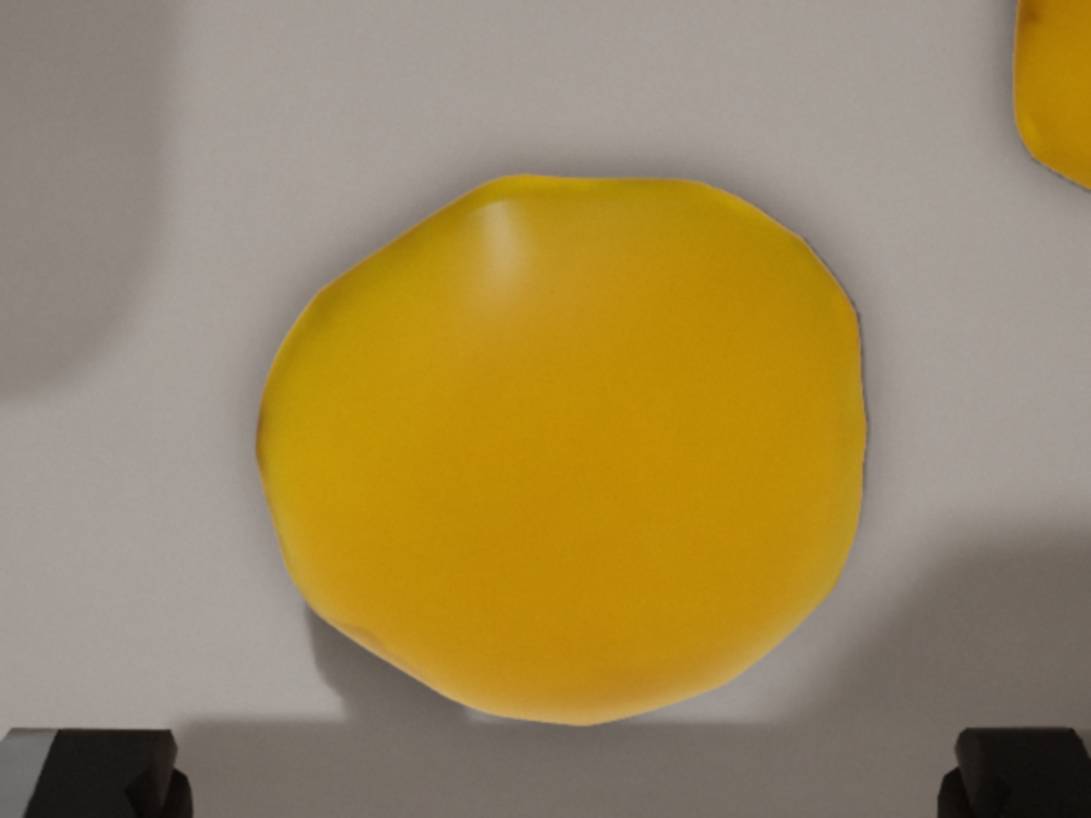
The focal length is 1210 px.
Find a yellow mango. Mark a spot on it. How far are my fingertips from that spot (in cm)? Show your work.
Where the fingertips would meet: pixel (565, 751), depth ≈ 12.1 cm
Yellow mango: pixel (546, 397), depth ≈ 12.6 cm
Ahead = object depth − fingertip depth = 12.6 − 12.1 = 0.5 cm
Right of the fingertips ≈ -0.2 cm
Down from the fingertips ≈ -3.5 cm
Distance = √(ahead² + right² + down²) = √(0.5² + (-0.2)² + (-3.5)²) = 3.5 cm
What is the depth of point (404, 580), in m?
0.141
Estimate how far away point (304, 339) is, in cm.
13.3
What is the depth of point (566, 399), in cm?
12.6
